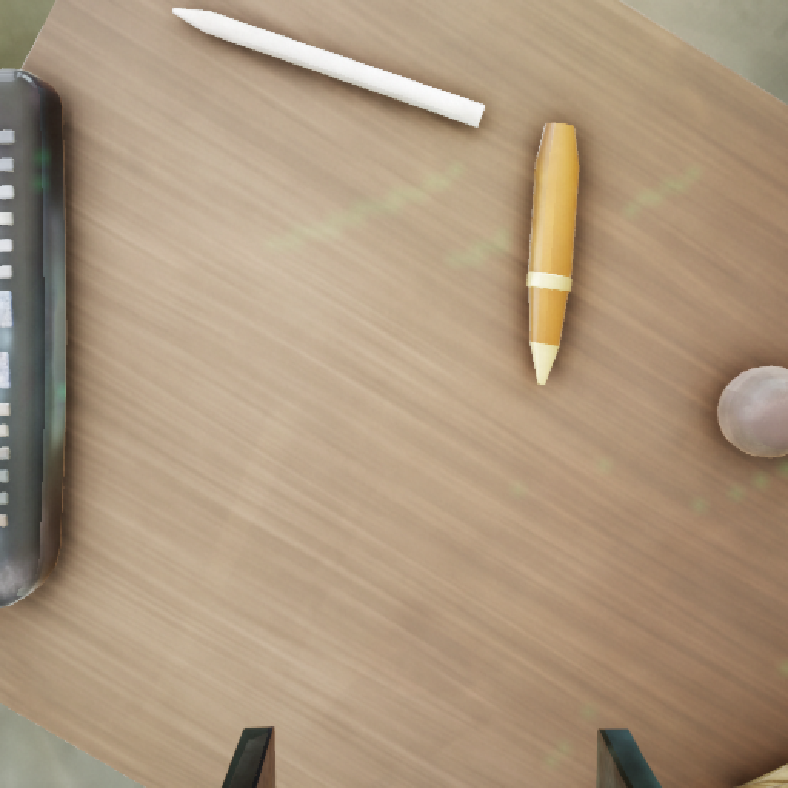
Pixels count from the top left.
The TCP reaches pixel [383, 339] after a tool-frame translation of 0.6 in to the left, 3.7 in up and 5.4 in forward.
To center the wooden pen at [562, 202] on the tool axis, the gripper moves 2.2 in to the right and 5.8 in up.
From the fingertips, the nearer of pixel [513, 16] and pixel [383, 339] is pixel [383, 339].
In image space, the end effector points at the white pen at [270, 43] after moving up.
